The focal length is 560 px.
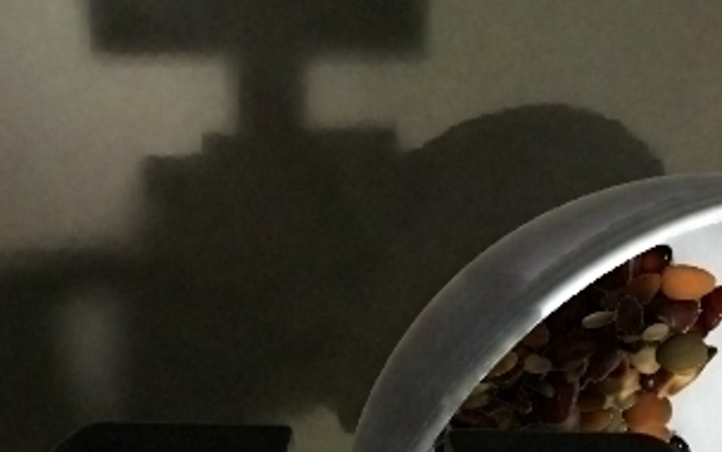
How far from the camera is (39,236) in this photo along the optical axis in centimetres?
17.8

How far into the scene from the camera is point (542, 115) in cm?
21.5

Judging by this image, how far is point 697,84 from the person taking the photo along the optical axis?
23.2 centimetres

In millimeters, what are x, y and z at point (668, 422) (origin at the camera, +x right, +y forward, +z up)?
(97, 185, -61)

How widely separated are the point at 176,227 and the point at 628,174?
0.183 meters

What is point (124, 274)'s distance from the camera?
191 millimetres

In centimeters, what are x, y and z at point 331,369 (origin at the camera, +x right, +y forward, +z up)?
(-1.2, 23.0, -5.6)

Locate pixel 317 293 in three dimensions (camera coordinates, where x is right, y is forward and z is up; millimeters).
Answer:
(-17, 215, -24)

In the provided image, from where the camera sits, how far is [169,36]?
0.548ft

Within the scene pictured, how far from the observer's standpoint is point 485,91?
0.205m

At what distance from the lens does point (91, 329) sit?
194mm

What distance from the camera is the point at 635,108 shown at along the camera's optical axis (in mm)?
227

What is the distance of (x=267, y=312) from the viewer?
0.212 metres
